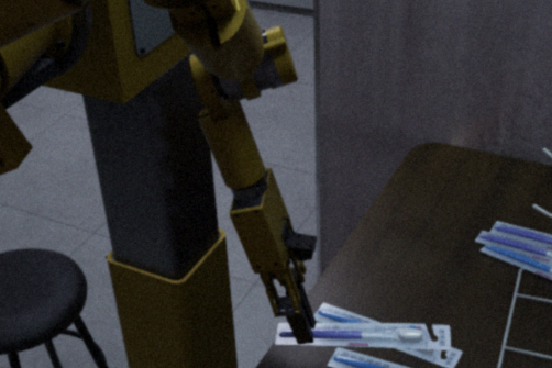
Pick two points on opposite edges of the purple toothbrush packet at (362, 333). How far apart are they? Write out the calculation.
Physical size ≈ 22.4 cm
Endpoints: (277, 331), (450, 337)
Size in the image = √((450 - 277)² + (337 - 331)²) = 173 px
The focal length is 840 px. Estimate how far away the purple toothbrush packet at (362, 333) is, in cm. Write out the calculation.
Depth = focal length · physical size / size in the image = 840 · 22.4 / 173 = 108.8 cm
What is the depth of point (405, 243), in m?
1.431
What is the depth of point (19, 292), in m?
1.833
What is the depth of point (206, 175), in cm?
137.8
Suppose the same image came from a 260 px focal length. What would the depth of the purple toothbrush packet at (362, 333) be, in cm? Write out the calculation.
Depth = focal length · physical size / size in the image = 260 · 22.4 / 173 = 33.7 cm
